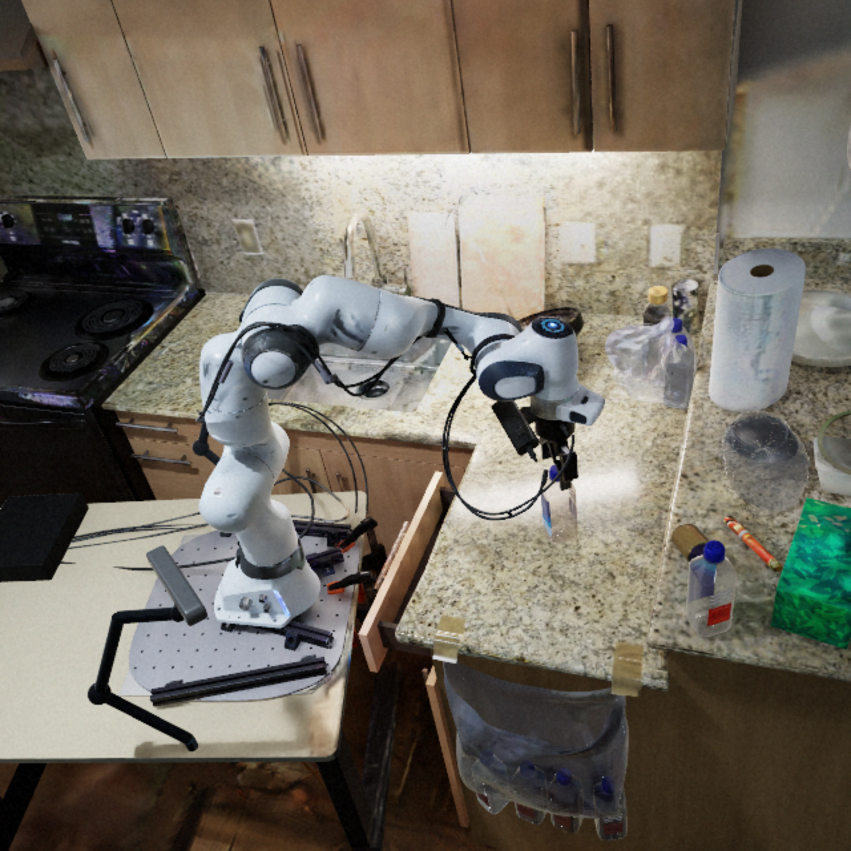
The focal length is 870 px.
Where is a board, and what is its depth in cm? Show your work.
Pixel: (436, 251)
Endpoints: (411, 261), (457, 257)
Size in the image = √((457 − 411)² + (261 − 257)²) = 46 px
Actual size ≈ 13.7 cm
Depth = focal length × actual size ÷ size in the image = 870 × 13.7 ÷ 46 = 259.1 cm
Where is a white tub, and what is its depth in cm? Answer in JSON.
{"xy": [827, 475], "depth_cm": 158.7}
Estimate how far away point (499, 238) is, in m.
2.336
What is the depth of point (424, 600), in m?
1.709
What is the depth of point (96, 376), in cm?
242.3
